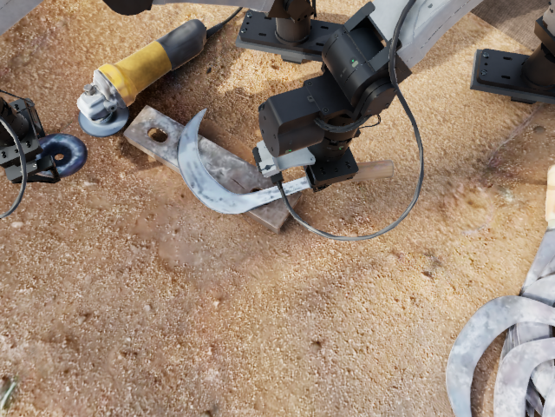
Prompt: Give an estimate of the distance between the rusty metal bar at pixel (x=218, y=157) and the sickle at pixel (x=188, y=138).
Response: The distance is about 6.7 cm.

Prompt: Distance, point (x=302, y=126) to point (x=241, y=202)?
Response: roughly 25.7 cm

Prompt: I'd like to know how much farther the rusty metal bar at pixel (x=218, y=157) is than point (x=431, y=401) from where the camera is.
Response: The rusty metal bar at pixel (x=218, y=157) is 11.1 cm farther back.

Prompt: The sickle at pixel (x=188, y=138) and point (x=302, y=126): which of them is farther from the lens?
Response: The sickle at pixel (x=188, y=138) lies farther out.

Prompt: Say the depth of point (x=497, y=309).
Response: Depth: 57.5 cm.

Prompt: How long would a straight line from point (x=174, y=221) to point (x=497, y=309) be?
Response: 53.8 cm or so.

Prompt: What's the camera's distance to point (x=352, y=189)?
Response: Maybe 69.3 cm.

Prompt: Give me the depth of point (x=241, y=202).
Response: 65.5 cm, roughly.

